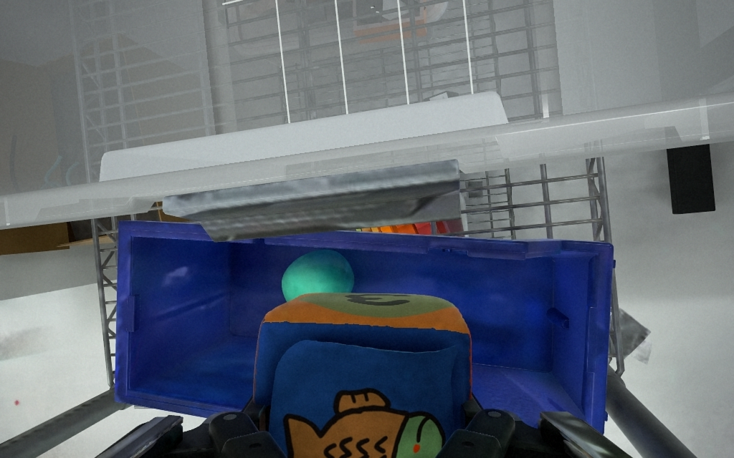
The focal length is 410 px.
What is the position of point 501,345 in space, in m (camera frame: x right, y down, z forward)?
(0.124, 0.107, 0.376)

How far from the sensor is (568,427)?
115 mm

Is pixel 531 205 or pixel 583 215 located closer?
pixel 531 205

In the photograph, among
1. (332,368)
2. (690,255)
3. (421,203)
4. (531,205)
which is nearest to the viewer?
(332,368)

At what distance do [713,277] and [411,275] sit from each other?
970 mm

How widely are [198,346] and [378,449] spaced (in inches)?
11.99

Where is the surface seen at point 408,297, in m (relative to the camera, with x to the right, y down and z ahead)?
(0.018, 0.031, 0.182)

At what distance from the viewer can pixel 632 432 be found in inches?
10.89

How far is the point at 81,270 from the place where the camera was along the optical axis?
1.169 meters

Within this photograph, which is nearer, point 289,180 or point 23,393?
point 289,180

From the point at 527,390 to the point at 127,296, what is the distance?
1.062 ft

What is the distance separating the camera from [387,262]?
39.6 cm

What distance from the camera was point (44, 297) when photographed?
136.1 cm

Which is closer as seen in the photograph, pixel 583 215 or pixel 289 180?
pixel 289 180

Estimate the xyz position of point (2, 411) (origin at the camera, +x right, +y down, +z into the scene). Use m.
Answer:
(-1.258, 0.630, 1.409)

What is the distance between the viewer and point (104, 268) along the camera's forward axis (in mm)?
465

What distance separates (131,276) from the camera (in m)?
0.303

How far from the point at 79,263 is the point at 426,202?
51.75 inches

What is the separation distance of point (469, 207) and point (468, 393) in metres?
0.968

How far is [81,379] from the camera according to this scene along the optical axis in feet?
4.393

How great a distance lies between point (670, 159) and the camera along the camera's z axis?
3.029 ft

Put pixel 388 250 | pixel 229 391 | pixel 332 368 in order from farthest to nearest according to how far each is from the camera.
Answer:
pixel 229 391 → pixel 388 250 → pixel 332 368

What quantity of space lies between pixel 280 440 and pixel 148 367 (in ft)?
0.796
